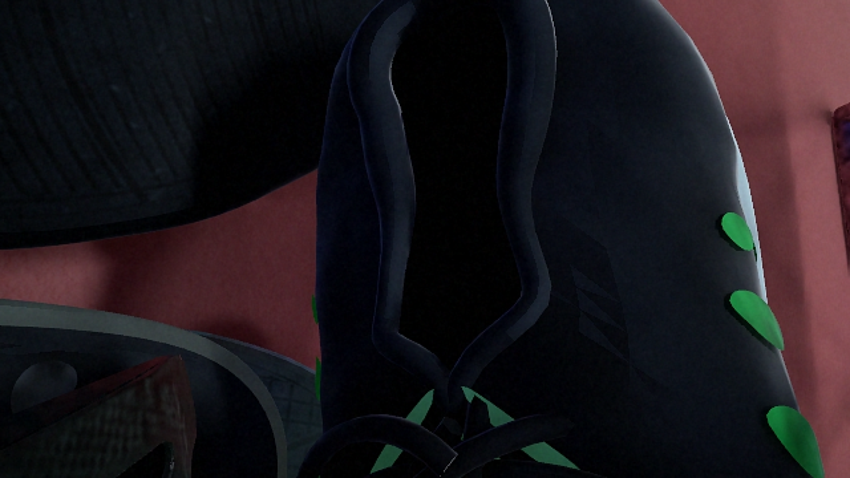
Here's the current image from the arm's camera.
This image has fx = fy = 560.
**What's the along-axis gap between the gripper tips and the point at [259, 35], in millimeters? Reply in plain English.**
Approx. 92 mm.

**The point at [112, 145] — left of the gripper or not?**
yes

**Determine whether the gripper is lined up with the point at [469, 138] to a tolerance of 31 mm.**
yes

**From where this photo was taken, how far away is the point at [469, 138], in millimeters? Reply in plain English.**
Somewhere near 136 mm.

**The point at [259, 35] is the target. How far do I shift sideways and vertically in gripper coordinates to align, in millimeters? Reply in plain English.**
Move 57 mm to the left and 43 mm up.

